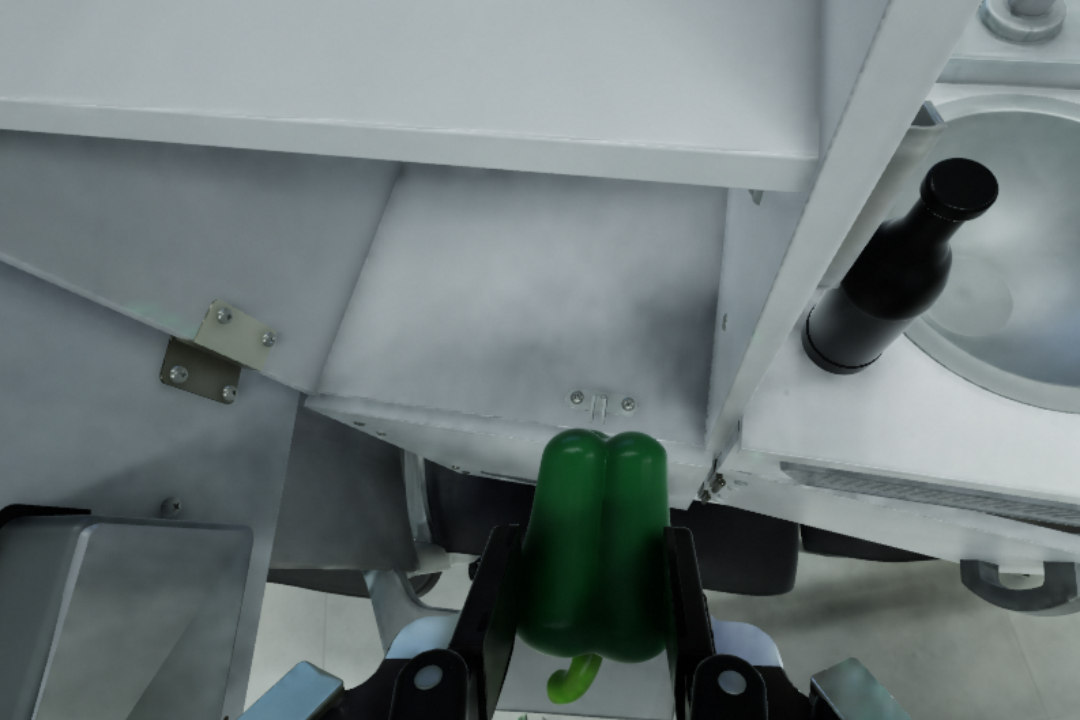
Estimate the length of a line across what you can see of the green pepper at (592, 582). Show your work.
Actual span ≈ 6.7 cm
Edge pixels: (589, 688), (597, 431)
Span in pixels = sqrt((597 - 589)^2 + (688 - 431)^2) = 257 px
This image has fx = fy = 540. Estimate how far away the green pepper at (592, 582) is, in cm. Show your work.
Depth = focal length * actual span / span in pixels = 540 * 6.7 / 257 = 14.1 cm
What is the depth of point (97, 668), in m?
0.176
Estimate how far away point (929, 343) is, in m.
0.225
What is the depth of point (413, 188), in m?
0.389
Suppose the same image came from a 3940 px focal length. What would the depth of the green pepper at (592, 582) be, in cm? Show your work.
Depth = focal length * actual span / span in pixels = 3940 * 6.7 / 257 = 102.7 cm
